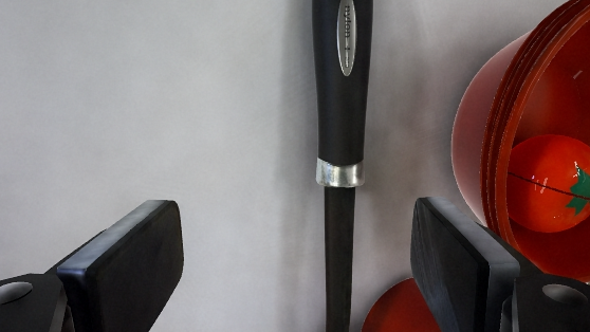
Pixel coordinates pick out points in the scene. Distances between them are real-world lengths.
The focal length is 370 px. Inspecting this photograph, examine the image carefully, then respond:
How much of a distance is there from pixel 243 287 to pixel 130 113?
0.108 meters

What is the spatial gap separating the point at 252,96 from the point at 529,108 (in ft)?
0.578

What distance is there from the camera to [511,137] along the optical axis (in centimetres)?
16.6

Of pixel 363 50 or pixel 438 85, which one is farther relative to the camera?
pixel 438 85

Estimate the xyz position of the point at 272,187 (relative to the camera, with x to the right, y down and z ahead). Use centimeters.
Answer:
(-1.2, 1.2, 20.2)

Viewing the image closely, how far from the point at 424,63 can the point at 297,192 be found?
10.8 cm

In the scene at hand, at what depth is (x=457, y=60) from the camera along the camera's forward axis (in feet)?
0.749

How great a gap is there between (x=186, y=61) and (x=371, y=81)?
0.100m

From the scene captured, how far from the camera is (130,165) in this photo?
0.174 m

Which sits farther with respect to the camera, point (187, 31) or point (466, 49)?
point (466, 49)

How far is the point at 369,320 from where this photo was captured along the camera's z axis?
236 millimetres

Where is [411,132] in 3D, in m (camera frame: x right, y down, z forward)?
(0.072, -0.020, 0.227)

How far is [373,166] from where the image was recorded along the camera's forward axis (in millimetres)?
222

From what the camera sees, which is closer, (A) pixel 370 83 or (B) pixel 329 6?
(B) pixel 329 6

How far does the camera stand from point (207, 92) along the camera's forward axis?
180 millimetres

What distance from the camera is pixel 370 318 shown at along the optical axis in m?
0.236

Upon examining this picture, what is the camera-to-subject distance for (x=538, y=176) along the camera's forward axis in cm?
20.1
